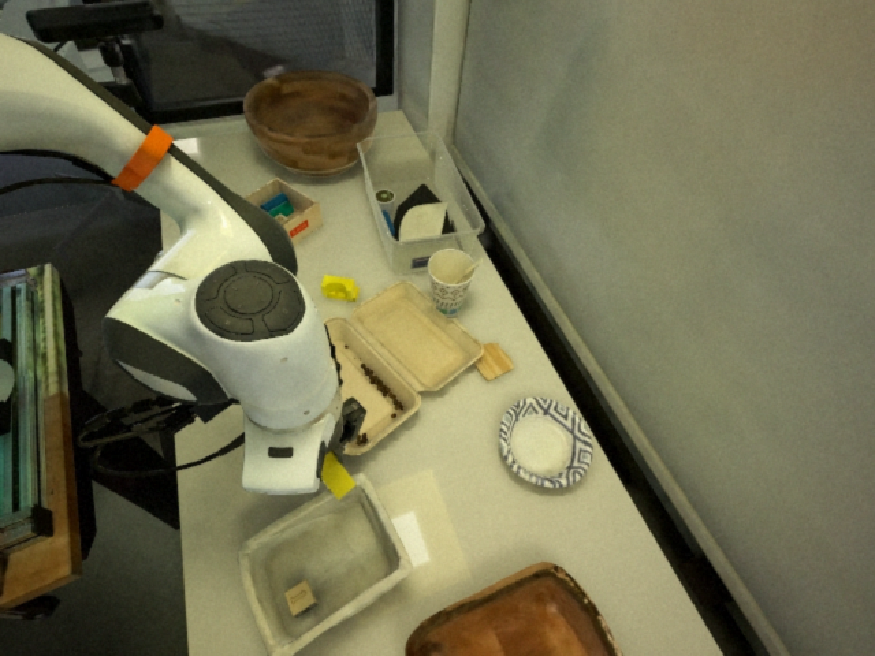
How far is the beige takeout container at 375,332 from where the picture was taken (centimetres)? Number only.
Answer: 86.2
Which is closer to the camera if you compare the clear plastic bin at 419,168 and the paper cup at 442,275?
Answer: paper cup
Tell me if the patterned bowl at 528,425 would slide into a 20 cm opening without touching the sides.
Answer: yes
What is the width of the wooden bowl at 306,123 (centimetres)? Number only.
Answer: 27.6
